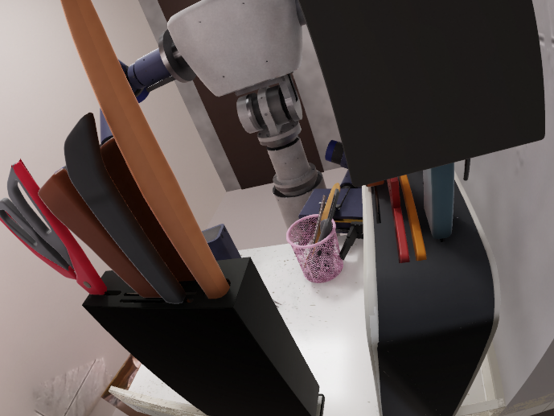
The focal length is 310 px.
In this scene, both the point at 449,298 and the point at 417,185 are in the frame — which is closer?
the point at 449,298

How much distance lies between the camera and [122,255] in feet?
0.583

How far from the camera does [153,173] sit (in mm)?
142

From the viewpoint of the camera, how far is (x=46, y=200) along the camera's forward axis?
164 mm

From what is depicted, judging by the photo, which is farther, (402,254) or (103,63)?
(402,254)

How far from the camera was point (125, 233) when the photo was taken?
0.157 m

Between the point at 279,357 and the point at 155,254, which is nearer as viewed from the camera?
the point at 155,254

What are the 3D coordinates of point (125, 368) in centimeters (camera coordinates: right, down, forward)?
(-58.0, 62.8, 100.7)

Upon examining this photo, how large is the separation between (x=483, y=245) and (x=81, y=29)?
0.246m

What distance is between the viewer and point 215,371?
0.778ft

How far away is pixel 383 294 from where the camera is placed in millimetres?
173

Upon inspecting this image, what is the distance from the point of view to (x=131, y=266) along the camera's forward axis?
0.182m

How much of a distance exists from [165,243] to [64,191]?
0.071m

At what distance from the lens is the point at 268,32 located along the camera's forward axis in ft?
2.080

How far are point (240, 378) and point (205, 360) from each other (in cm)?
3.6

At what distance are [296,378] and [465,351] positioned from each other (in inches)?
5.79

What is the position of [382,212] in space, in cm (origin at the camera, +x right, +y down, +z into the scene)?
(7.9, 0.3, 22.7)
